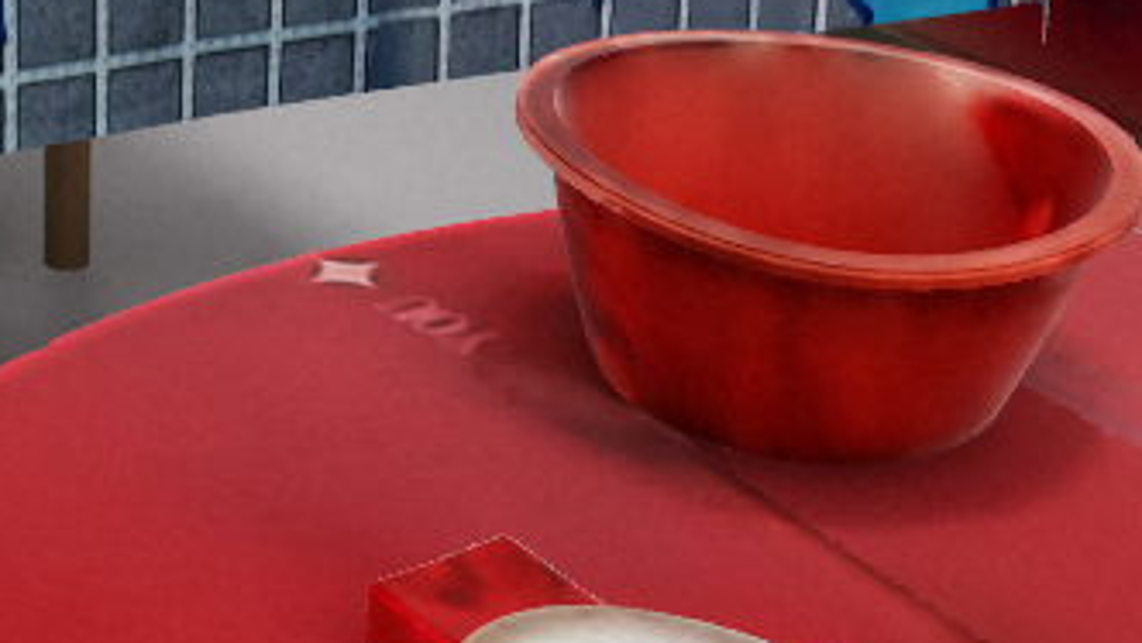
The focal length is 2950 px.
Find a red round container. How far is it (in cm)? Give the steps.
Location: (923, 266)
Opposite edges: (561, 226), (1079, 273)
Span in the image = sqrt((1079 - 561)**2 + (273 - 226)**2) = 520 px
Physical span ~ 14.2 cm
Distance = focal length * physical span / span in the image = 2950 * 14.2 / 520 = 80.6 cm
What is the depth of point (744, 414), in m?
0.804
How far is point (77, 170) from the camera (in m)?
1.977
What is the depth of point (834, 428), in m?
0.800
